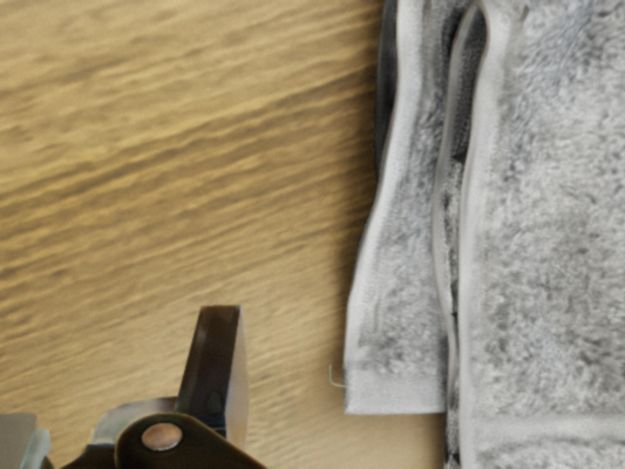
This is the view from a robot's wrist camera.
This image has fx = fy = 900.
please estimate depth for the spot at (187, 333)
Give it in mm. -> 244 millimeters
Looking at this photo, is the spot at (323, 285) farther from the camera than the spot at (61, 41)? -> yep
Find the depth of the spot at (33, 335). Give it in mm. -> 232 millimeters
Please report the distance between the lens and the spot at (532, 19). Give it in mm. -> 197 millimeters
I need the actual distance from the spot at (532, 19) to the spot at (61, 41), not the on-screen one. Give it in mm. -> 107 millimeters
